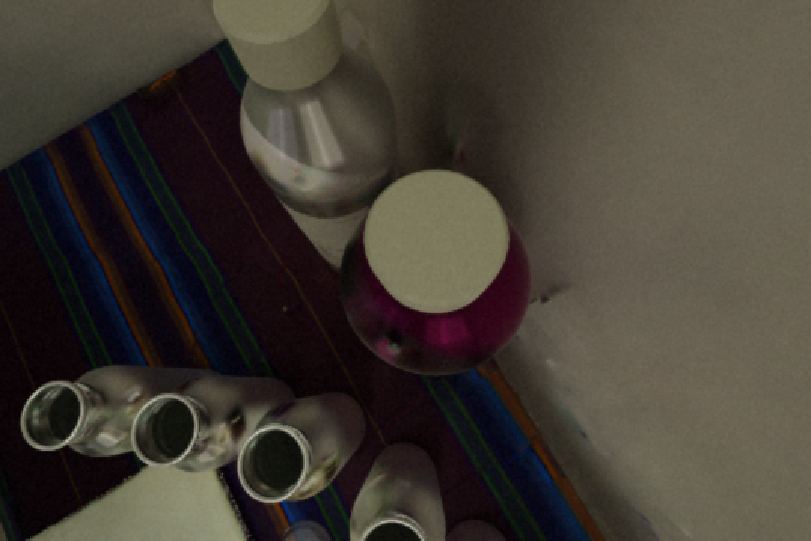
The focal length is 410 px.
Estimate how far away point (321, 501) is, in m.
0.333
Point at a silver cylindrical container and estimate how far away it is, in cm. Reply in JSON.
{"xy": [285, 463], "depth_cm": 27.5}
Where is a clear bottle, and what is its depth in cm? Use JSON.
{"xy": [302, 535], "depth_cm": 29.6}
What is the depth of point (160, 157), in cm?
42.2
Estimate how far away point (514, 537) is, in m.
0.318
